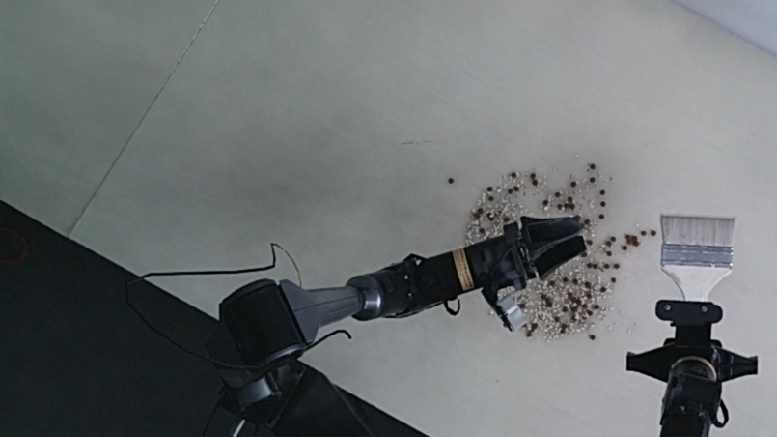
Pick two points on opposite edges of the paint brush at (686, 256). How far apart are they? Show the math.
Physical span ≈ 9.3 cm
Edge pixels: (661, 255), (732, 259)
Span in the image = √((732 - 661)² + (259 - 255)²) = 71 px
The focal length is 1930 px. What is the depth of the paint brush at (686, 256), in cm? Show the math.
Distance = focal length · physical span / span in the image = 1930 · 9.3 / 71 = 252.8 cm
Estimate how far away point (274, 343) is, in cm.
220.9
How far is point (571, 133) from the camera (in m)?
2.720
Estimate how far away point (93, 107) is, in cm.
274.9
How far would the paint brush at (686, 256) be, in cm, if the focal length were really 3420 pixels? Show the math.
Distance = focal length · physical span / span in the image = 3420 · 9.3 / 71 = 448.0 cm
